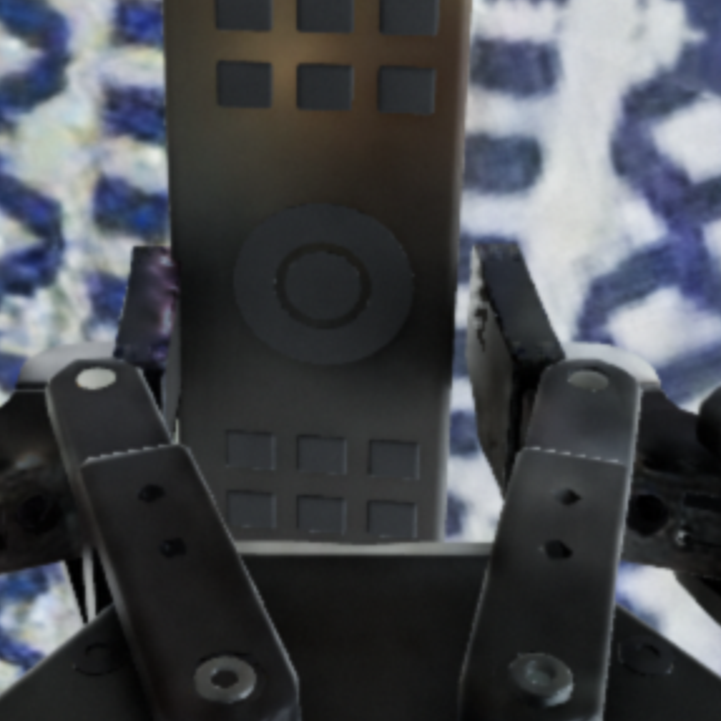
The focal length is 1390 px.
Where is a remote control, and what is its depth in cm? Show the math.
Position in the image: (345, 21)
Edge pixels: (168, 183), (462, 183)
Apparent span = 462 − 168 = 294 px
Real span ≈ 4.1 cm
Distance = focal length × real span ÷ apparent span = 1390 × 4.1 ÷ 294 = 19.4 cm
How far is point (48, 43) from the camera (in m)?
0.280
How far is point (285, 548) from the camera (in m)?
0.141
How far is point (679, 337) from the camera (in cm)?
28.6
